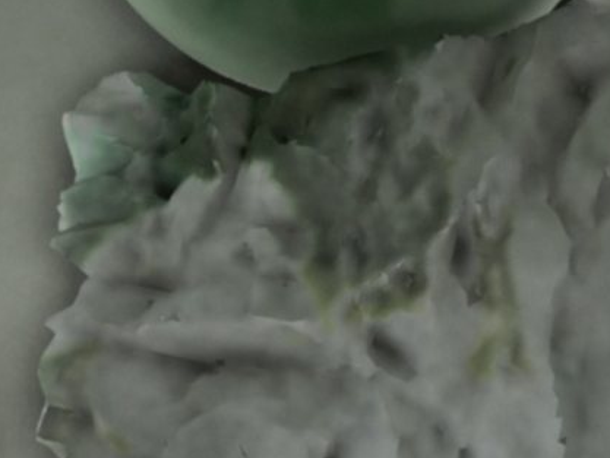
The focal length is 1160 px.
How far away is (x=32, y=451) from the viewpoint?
0.14 m

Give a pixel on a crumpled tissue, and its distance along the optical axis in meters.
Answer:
(319, 454), 0.111 meters

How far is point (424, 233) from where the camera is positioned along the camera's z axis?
0.351 feet

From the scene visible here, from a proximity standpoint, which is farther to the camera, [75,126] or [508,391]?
[75,126]

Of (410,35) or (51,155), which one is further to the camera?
(51,155)

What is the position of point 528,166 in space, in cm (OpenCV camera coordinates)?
(2.2, -0.6, 11.2)

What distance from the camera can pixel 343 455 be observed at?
112 mm

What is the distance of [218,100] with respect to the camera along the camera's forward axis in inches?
4.81

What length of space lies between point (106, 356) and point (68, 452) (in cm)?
1.1

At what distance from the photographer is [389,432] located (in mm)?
109

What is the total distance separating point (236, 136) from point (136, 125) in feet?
0.05

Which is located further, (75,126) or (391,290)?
(75,126)

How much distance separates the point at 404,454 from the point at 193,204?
0.03m

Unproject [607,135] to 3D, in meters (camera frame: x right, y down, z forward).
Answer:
(0.029, -0.009, 0.110)

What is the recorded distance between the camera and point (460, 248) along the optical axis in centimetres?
11.2

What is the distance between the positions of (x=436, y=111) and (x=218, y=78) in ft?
0.13

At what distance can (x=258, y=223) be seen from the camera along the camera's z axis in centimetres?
11.6

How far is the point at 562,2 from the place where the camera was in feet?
0.47
